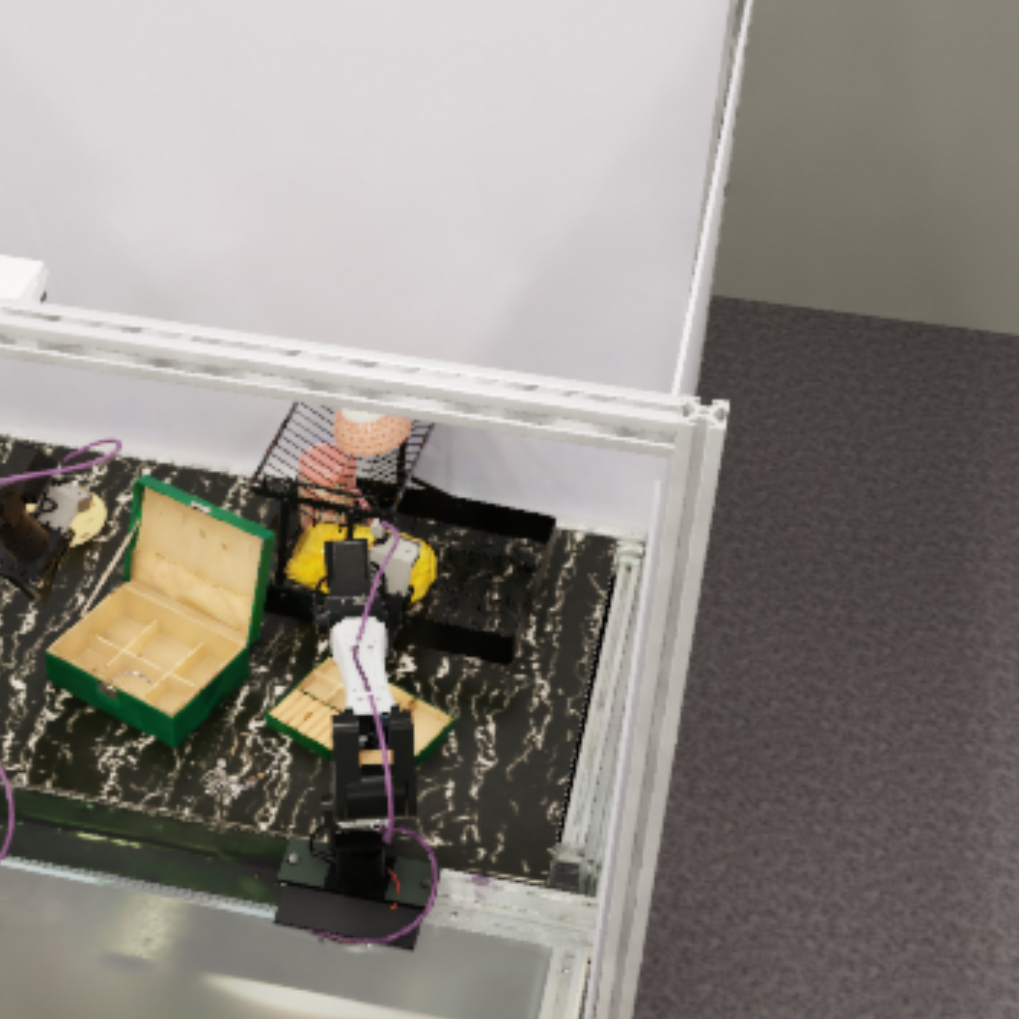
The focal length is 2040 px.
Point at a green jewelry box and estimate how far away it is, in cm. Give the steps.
Location: (221, 568)
Edge pixels: (118, 717), (227, 509)
Size in the image = √((227 - 118)² + (717 - 509)²) = 235 px
True size ≈ 32.4 cm
Distance = focal length · true size / size in the image = 2040 · 32.4 / 235 = 281.3 cm
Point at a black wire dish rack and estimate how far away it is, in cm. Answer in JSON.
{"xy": [429, 505], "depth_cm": 310.9}
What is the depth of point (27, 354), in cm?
184.4
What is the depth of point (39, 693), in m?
2.870
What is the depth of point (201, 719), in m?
2.821
